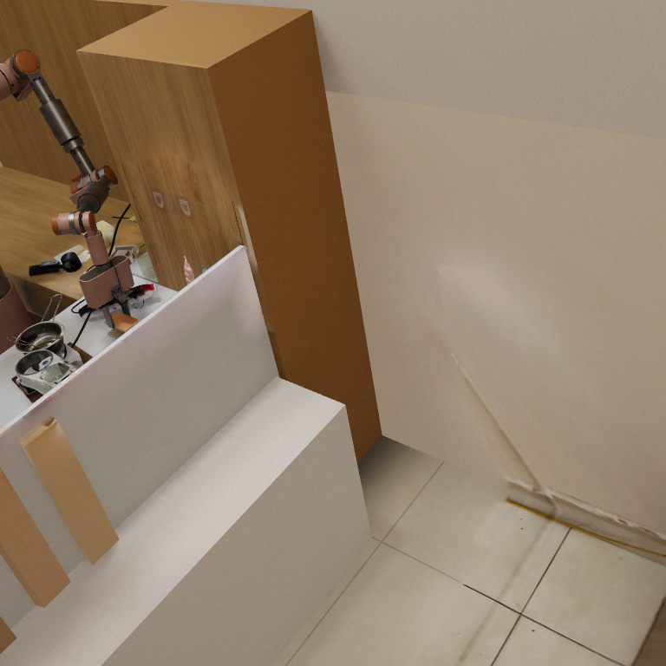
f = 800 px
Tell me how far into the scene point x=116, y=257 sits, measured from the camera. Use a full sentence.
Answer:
The distance from the camera to point x=116, y=257 is 2.11m.
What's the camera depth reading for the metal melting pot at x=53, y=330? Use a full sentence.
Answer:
From the viewpoint of this photo, the metal melting pot at x=53, y=330 is 2.05m away.
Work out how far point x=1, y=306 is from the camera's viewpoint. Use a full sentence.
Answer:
In camera coordinates, point x=1, y=306 has a depth of 2.31m.
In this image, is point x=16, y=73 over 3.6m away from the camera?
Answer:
No
